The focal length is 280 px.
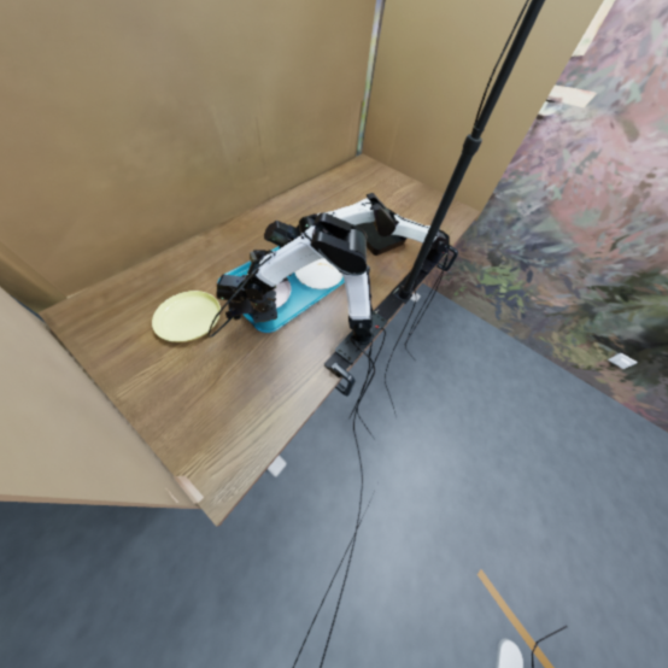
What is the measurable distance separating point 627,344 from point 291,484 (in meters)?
1.861

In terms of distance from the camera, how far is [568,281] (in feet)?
4.247

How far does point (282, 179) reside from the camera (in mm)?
1214

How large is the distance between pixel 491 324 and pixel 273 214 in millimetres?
1614

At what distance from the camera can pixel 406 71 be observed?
106.9cm

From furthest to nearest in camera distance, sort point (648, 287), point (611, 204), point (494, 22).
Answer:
point (648, 287) → point (611, 204) → point (494, 22)

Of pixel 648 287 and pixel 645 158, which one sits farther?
pixel 648 287

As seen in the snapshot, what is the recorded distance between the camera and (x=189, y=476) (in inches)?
29.17

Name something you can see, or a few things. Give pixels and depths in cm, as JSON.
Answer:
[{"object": "plate", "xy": [170, 324], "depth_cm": 91.3}]

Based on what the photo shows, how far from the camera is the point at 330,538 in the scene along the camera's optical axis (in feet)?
4.331

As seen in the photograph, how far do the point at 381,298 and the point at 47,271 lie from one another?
1038mm

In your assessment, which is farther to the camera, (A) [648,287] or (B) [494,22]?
(A) [648,287]

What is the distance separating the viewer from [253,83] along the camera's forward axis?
84.2 cm

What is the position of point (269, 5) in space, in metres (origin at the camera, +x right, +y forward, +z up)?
(-0.196, 0.709, 1.029)

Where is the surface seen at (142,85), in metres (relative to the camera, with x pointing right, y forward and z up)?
(-0.497, 0.686, 0.674)

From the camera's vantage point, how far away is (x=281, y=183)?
4.033ft

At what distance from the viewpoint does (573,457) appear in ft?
4.830

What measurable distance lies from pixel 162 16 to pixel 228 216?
0.615 m
